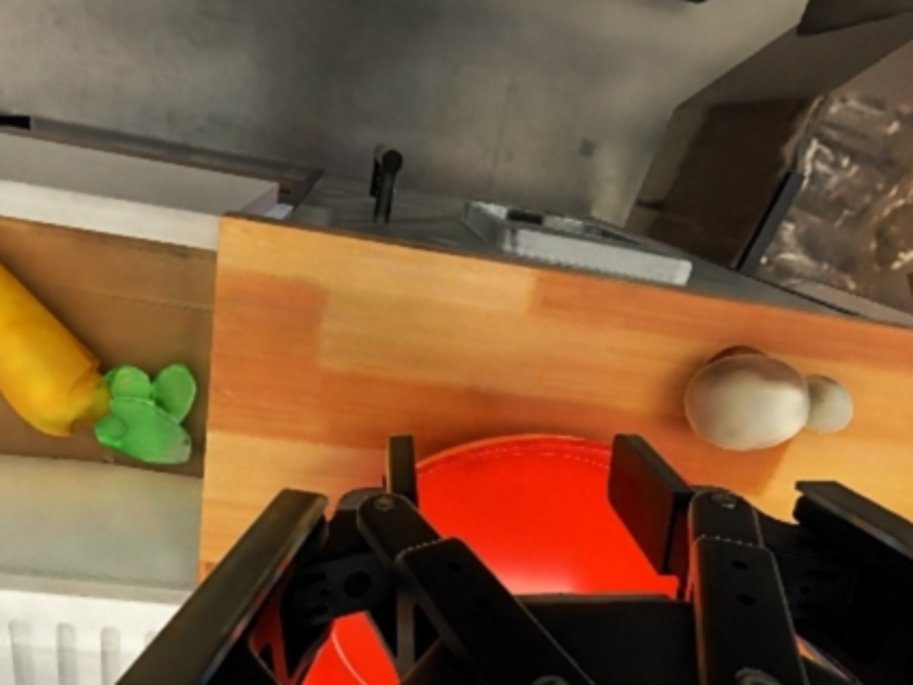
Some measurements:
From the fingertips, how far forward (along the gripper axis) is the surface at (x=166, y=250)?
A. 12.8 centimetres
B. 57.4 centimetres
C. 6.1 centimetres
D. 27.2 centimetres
A.
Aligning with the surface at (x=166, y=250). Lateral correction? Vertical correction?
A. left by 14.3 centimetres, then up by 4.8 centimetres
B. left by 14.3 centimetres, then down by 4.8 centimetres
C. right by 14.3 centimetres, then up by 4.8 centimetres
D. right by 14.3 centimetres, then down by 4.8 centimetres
A.
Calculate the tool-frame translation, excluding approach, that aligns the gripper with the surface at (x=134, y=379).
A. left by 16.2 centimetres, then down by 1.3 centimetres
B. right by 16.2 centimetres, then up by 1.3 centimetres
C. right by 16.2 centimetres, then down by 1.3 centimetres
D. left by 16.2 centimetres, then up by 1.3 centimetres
A.
